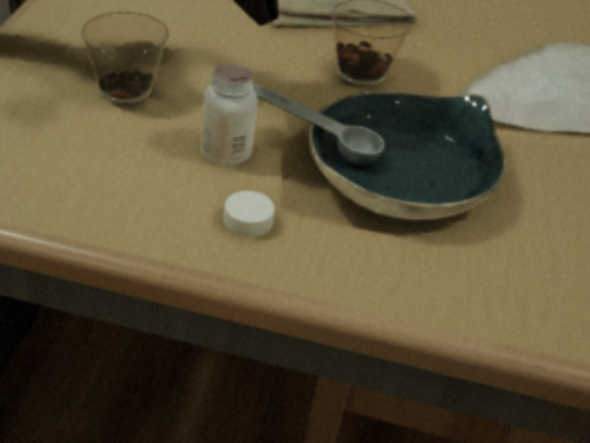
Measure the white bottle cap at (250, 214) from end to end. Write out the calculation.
Actual span ≈ 4.4 cm
Opposite edges: (223, 214), (273, 214)
Apparent span = 273 - 223 = 50 px
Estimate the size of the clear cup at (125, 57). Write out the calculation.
Actual span ≈ 9.9 cm
Opposite edges: (125, 12), (125, 102)
Apparent span = 102 - 12 = 90 px
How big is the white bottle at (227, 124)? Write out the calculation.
Actual span ≈ 9.6 cm
Opposite edges: (223, 165), (234, 64)
Apparent span = sqrt((234 - 223)^2 + (165 - 64)^2) = 102 px
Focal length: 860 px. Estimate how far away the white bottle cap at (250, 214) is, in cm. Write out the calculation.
Depth = focal length * actual span / apparent span = 860 * 4.4 / 50 = 75.7 cm
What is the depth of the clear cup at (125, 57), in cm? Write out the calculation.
Depth = focal length * actual span / apparent span = 860 * 9.9 / 90 = 94.6 cm
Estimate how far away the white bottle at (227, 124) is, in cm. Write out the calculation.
Depth = focal length * actual span / apparent span = 860 * 9.6 / 102 = 80.9 cm
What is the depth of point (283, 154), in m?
0.845
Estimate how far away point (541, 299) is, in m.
0.709
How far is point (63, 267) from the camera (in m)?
0.730
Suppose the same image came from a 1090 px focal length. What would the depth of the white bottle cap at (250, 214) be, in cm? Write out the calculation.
Depth = focal length * actual span / apparent span = 1090 * 4.4 / 50 = 95.9 cm
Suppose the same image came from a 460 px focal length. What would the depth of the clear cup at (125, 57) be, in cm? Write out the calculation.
Depth = focal length * actual span / apparent span = 460 * 9.9 / 90 = 50.6 cm
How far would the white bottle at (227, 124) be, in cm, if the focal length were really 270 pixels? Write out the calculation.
Depth = focal length * actual span / apparent span = 270 * 9.6 / 102 = 25.4 cm
